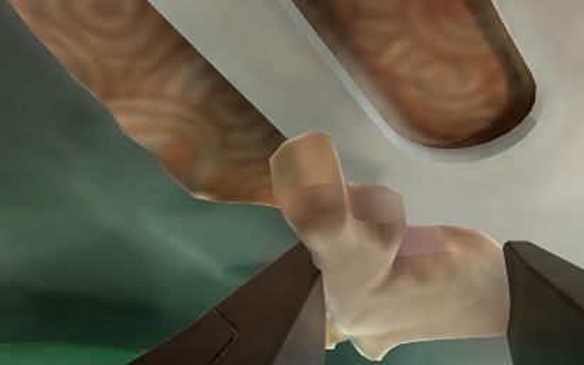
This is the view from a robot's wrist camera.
The photo places pixel (37, 32) at a depth of eleven centimetres.
Pixel (88, 29) and pixel (239, 219) sit about six centimetres from each other.
The photo places pixel (534, 136) at a depth of twelve centimetres.
The scene depth at pixel (576, 155) is twelve centimetres.
